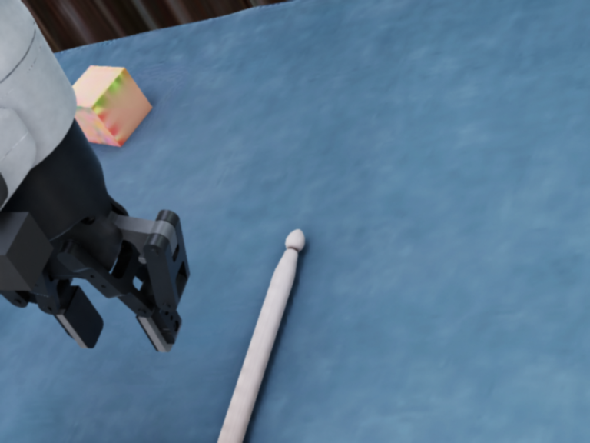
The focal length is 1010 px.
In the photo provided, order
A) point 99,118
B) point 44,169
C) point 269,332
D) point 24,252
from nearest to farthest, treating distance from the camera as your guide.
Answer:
1. point 24,252
2. point 44,169
3. point 269,332
4. point 99,118

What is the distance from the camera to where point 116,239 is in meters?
0.526

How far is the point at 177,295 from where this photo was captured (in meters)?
0.554

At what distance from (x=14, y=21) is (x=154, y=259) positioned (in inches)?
5.64

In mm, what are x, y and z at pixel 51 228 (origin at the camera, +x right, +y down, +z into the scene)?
(-120, 4, 499)

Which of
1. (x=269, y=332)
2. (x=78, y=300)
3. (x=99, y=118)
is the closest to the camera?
(x=78, y=300)

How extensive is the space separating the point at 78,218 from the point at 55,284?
0.281 feet

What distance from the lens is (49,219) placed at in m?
0.495

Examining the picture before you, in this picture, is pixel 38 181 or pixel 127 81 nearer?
pixel 38 181

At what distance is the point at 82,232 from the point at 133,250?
4.5cm

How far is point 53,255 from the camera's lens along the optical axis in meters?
0.548

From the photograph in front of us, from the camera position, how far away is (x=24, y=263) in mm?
446

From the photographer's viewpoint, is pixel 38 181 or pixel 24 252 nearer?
pixel 24 252

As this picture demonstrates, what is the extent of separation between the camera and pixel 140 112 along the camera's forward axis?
0.934 m

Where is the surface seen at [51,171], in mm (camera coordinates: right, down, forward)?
(-117, -24, 484)

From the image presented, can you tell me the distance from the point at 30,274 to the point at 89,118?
47.9cm

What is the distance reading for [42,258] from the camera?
458 mm

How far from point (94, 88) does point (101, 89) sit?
1.0 centimetres

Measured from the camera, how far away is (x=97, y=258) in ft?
1.771

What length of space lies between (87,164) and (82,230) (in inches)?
1.48

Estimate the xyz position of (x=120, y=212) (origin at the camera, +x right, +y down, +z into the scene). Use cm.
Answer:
(-9.2, -0.5, 53.0)

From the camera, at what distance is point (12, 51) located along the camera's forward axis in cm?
44.2
